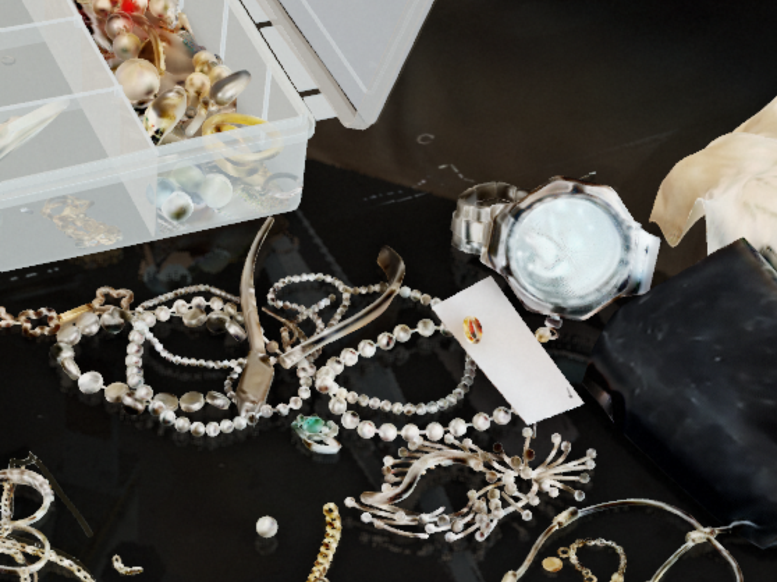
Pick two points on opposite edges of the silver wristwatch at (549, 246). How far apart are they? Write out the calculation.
Actual size ≈ 5.0 cm
Edges: (512, 290), (602, 185)
Size in the image = √((602 − 512)² + (290 − 185)²) = 138 px
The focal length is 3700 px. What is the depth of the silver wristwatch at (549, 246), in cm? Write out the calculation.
Distance = focal length × actual size / size in the image = 3700 × 5.0 / 138 = 134.1 cm
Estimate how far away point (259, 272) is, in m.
1.337
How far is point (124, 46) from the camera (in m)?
1.382
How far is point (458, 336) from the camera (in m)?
1.307
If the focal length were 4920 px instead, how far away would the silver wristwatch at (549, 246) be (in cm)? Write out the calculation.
Distance = focal length × actual size / size in the image = 4920 × 5.0 / 138 = 178.3 cm
